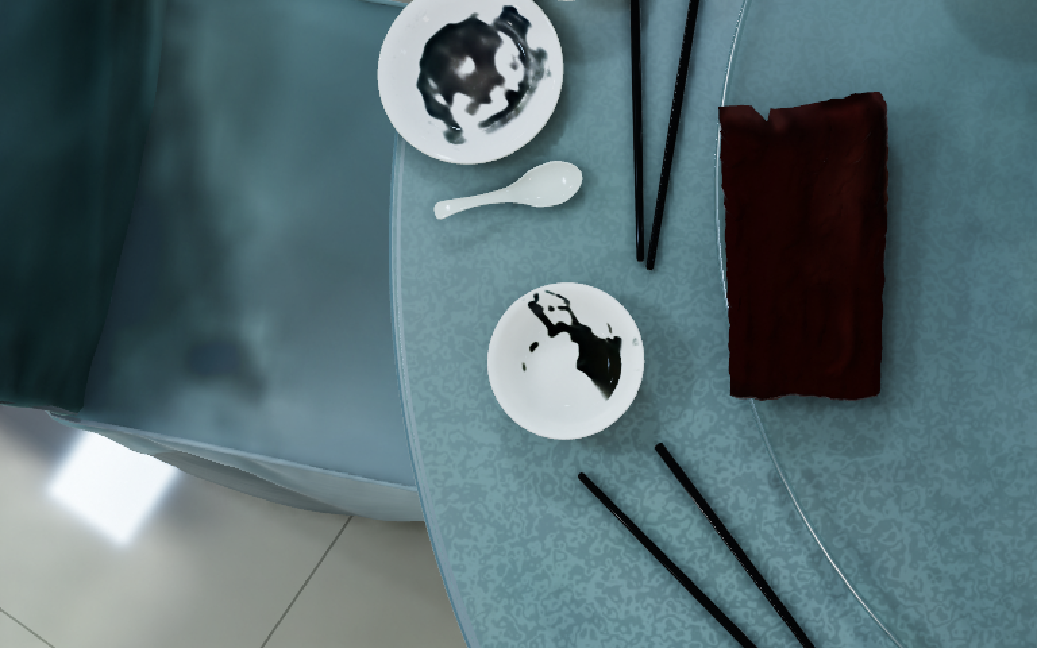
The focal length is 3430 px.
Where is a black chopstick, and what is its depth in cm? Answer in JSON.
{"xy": [667, 170], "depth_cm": 259.0}
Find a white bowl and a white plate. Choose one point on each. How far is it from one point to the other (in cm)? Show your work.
White bowl: pixel (561, 382), depth ≈ 258.2 cm
White plate: pixel (505, 83), depth ≈ 262.0 cm
Offset across the image ≈ 23.2 cm
Depth offset = 262.0 − 258.2 = 3.8 cm
Total distance = √(offset across the image² + depth offset²) = √(23.2² + 3.8²) = 23.5 cm
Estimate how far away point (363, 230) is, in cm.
294.9
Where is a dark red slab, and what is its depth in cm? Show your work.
Position in the image: (806, 236)
Opposite edges: (802, 105), (812, 395)
Size in the image = √((812 − 802)² + (395 − 105)²) = 290 px
True size ≈ 21.5 cm
Distance from the camera = focal length × true size / size in the image = 3430 × 21.5 / 290 = 254.3 cm
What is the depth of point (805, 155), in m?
2.53
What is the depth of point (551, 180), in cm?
260.6
